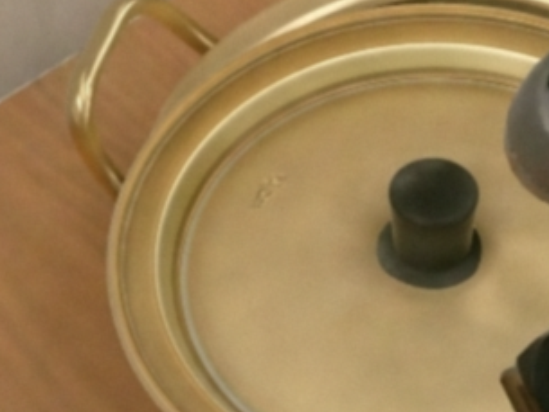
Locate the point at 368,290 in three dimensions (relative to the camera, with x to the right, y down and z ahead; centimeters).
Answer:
(2.4, 2.2, 101.9)

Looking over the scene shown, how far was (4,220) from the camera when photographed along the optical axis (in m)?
1.131

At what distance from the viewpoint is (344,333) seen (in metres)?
1.013

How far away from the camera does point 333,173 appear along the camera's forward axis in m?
1.046

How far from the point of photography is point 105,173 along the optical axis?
3.461 ft

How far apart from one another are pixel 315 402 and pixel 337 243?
47 millimetres

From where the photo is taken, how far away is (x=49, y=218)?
1131 mm

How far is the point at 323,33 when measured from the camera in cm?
107.7

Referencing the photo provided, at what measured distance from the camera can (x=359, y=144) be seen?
105.2cm

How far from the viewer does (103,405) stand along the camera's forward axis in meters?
1.097

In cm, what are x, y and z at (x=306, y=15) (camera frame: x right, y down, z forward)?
(0.9, -5.2, 108.2)

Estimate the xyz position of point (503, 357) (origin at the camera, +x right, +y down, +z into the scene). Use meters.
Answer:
(0.058, 0.038, 1.008)

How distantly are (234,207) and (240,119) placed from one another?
29 millimetres

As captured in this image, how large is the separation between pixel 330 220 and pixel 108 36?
77mm

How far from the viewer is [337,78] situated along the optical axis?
1.074 m

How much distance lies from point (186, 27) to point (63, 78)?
91 mm

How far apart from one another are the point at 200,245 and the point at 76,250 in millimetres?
91
